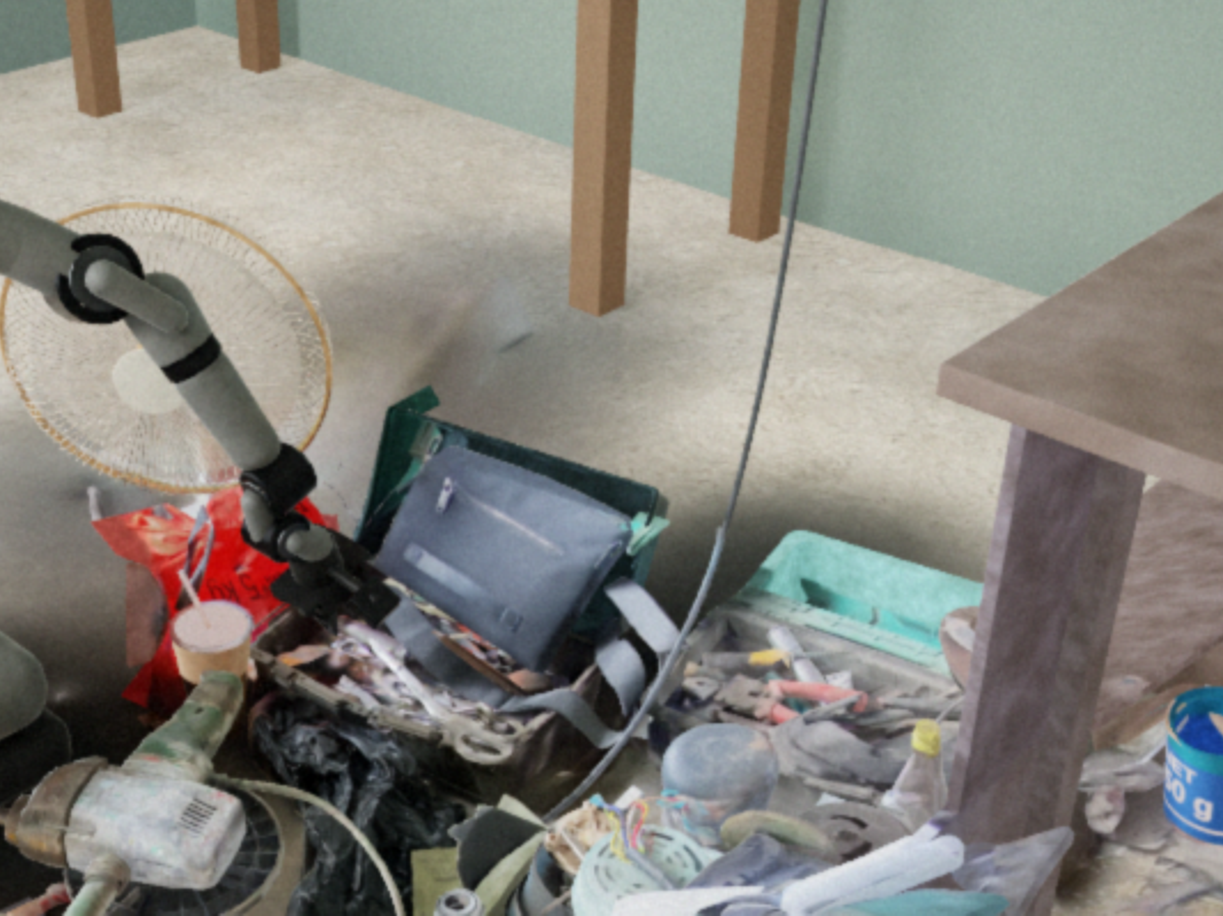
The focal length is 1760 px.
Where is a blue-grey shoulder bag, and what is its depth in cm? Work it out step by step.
Position in the image: (462, 561)
Opposite edges: (456, 619), (542, 475)
Size in the image = √((542 − 456)² + (619 − 475)²) = 168 px
True size ≈ 19.0 cm
Distance = focal length × true size / size in the image = 1760 × 19.0 / 168 = 199.0 cm
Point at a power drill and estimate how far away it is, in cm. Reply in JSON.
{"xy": [118, 818], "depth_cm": 142.7}
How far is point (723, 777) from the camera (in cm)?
156.5
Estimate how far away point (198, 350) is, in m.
1.744
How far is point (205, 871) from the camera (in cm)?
140.8
